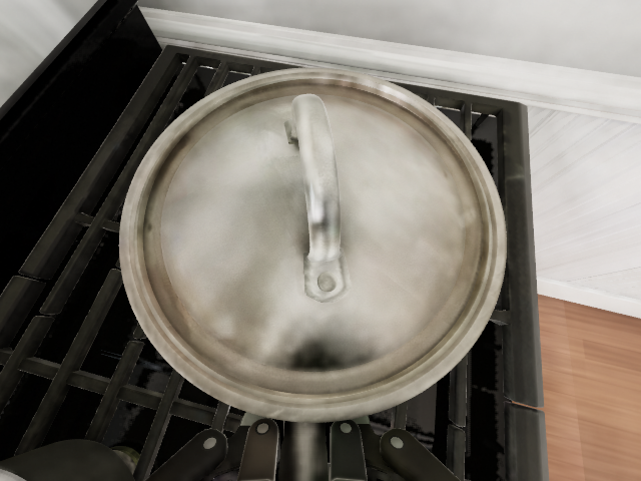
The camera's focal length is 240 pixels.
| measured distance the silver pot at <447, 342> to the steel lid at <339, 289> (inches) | 2.0 |
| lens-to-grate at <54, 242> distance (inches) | 10.0 |
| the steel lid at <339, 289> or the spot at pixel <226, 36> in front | steel lid at <339, 289> |
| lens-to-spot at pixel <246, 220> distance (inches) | 4.4 |
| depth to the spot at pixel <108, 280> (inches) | 9.4 |
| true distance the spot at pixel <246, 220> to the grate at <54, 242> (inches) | 11.4 |
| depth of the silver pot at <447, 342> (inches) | 4.2 |
